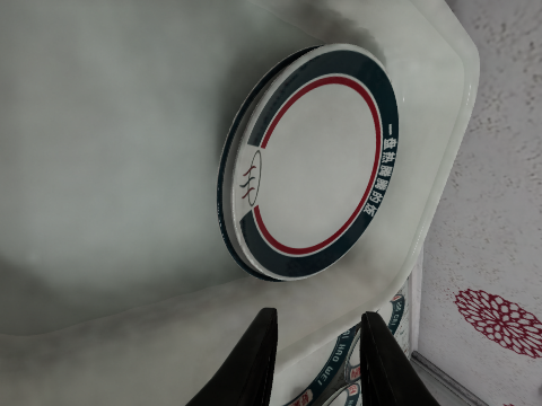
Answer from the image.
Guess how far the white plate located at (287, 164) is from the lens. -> roughly 19.3 cm
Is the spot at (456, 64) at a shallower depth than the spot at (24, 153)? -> no
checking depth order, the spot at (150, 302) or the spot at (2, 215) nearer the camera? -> the spot at (2, 215)
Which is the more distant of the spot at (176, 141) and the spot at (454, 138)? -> the spot at (454, 138)
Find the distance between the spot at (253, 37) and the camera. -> roughly 16.8 cm
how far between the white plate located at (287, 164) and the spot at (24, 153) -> roughly 13.0 cm
